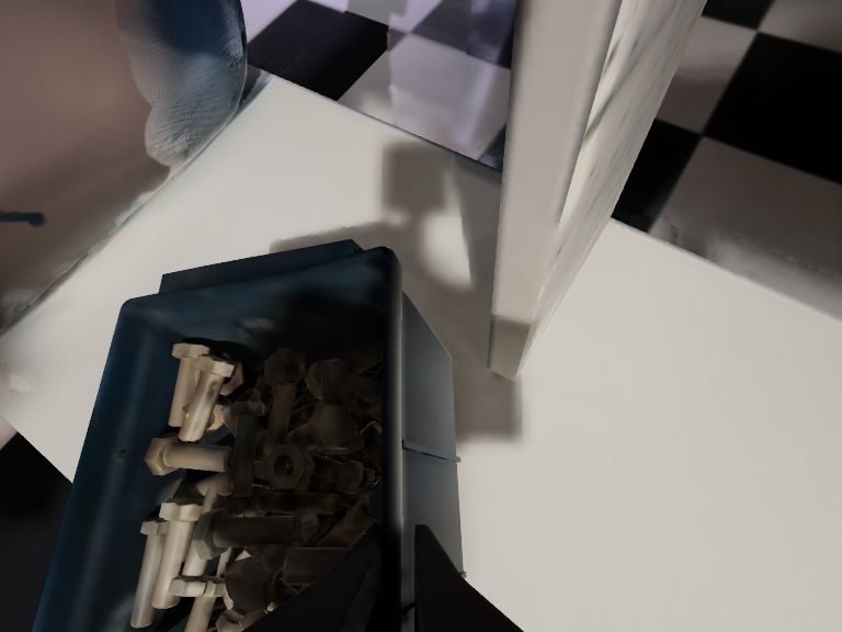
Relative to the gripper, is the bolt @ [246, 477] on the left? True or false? true
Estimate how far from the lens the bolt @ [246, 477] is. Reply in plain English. The picture puts the bolt @ [246, 477] at a depth of 14.4 cm.
